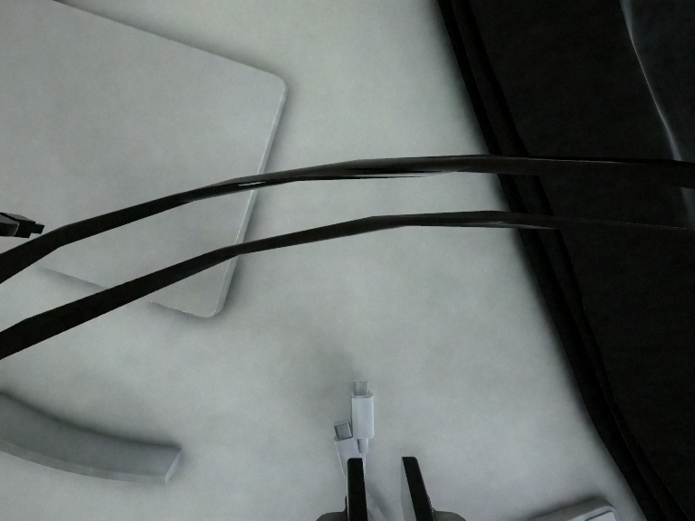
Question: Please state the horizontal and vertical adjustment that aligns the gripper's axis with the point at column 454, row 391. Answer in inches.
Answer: Right 1.6 in, then up 1.0 in

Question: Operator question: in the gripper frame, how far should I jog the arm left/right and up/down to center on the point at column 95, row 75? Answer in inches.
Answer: Left 5.2 in, then up 7.1 in

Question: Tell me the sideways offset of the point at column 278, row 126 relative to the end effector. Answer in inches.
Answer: Left 1.9 in

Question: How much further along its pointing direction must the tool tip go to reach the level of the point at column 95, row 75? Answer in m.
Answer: 0.023 m

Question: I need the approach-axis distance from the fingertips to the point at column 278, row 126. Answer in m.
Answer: 0.030 m

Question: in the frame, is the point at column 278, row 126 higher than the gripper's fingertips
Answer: Yes

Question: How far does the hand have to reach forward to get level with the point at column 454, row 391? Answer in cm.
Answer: 2.6 cm

